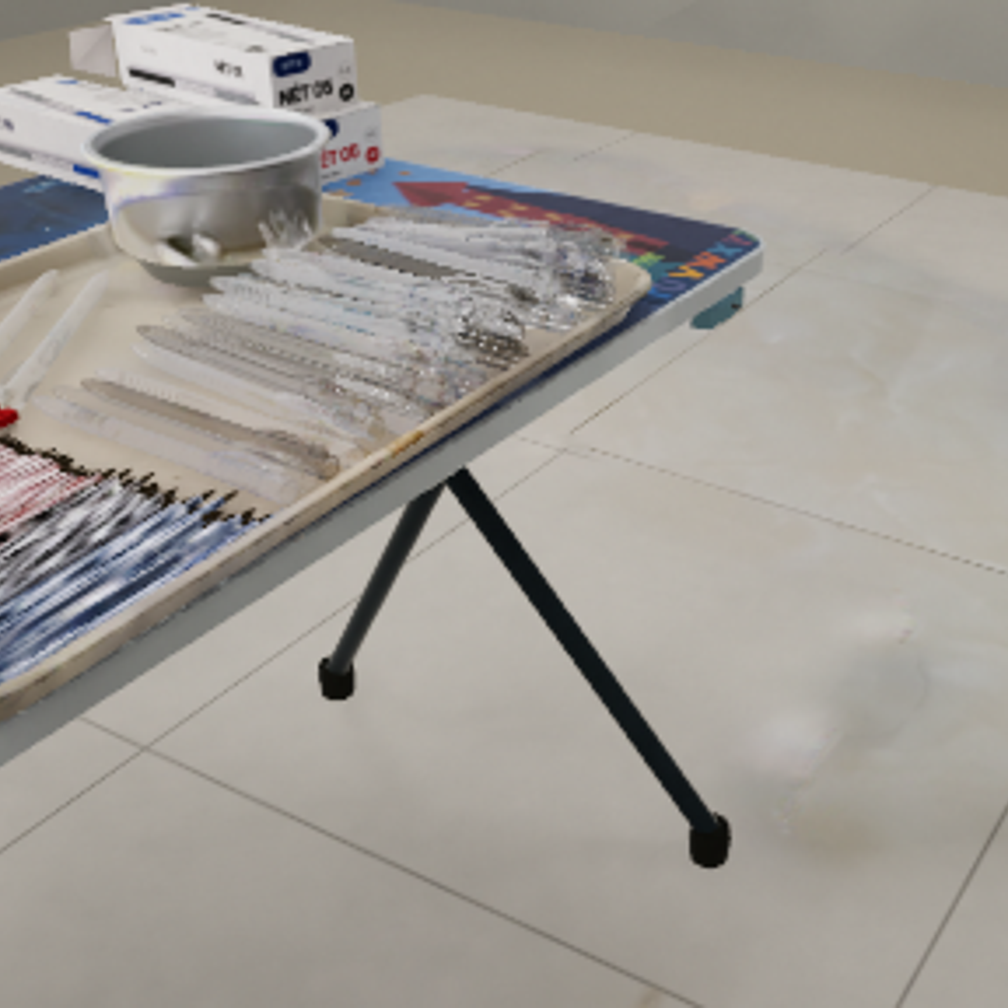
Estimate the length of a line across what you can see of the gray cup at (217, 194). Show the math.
True span ≈ 9.9 cm
Endpoints: (105, 206), (321, 184)
Span in pixels = sqrt((321 - 105)^2 + (206 - 184)^2) = 217 px
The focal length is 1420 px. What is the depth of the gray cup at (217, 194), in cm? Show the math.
Distance from the camera = focal length * true span / span in pixels = 1420 * 9.9 / 217 = 64.8 cm
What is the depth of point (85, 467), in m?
0.522
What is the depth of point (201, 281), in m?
0.672
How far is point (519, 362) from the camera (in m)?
0.573
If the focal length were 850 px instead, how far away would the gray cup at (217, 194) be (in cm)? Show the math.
Distance from the camera = focal length * true span / span in pixels = 850 * 9.9 / 217 = 38.8 cm
